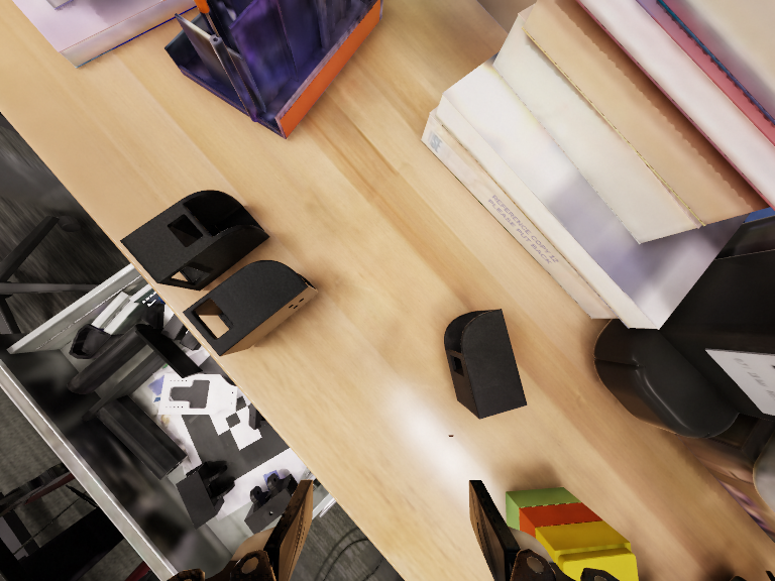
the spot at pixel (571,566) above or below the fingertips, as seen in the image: Below
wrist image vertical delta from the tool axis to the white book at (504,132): Up: 259 mm
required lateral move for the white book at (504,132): Right
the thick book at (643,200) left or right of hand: Right
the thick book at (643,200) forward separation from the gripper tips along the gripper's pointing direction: 32 mm
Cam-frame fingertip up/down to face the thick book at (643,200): Up
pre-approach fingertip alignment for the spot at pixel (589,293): Right: 205 mm; up: 118 mm
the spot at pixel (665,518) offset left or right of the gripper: Right: 286 mm
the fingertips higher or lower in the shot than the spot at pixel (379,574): Higher
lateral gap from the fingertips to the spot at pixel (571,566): Right: 127 mm
